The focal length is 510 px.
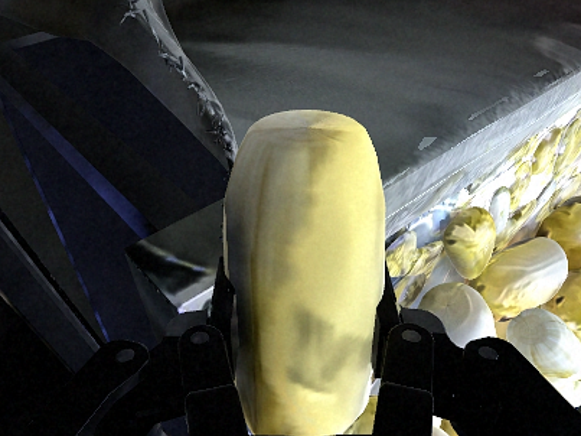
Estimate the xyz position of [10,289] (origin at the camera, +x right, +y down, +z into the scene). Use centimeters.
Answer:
(-12.0, 3.1, 22.0)

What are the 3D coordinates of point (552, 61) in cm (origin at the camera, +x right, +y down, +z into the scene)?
(22.1, -13.2, 43.5)

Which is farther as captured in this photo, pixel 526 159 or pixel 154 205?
pixel 526 159

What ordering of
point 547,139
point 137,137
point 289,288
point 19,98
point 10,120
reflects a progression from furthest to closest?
point 137,137, point 10,120, point 19,98, point 547,139, point 289,288

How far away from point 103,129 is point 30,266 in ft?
0.99

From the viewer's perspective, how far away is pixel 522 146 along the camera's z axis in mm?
475

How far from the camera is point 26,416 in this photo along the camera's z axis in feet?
1.64

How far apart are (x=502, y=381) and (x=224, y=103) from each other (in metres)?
0.34

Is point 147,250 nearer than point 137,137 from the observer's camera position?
Yes

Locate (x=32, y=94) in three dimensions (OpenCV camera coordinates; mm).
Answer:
(-287, -137, 572)

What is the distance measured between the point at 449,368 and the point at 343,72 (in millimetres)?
362

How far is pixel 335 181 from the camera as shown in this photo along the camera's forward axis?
0.12 m

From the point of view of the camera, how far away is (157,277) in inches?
10.71

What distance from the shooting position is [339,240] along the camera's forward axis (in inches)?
5.08

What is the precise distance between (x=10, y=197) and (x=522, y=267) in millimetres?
935

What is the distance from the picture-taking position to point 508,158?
0.46 metres

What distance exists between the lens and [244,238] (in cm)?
13.8

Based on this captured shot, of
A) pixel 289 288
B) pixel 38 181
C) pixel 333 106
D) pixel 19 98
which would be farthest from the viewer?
pixel 38 181

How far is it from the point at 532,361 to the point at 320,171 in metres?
0.49

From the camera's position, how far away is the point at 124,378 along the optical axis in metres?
0.12

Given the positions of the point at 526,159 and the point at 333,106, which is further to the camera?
the point at 526,159

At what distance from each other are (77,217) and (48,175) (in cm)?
9.4

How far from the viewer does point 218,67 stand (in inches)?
19.58
